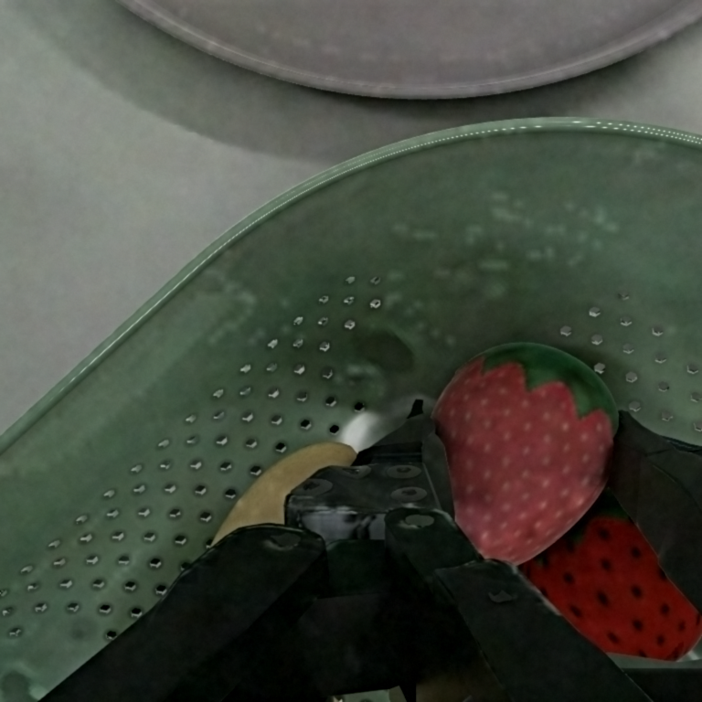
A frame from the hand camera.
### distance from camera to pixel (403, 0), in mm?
220 millimeters

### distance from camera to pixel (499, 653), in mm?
71 millimeters

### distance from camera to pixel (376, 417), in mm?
217 millimeters

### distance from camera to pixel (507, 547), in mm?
174 millimeters

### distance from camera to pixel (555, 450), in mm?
171 millimeters

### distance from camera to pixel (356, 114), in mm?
223 millimeters

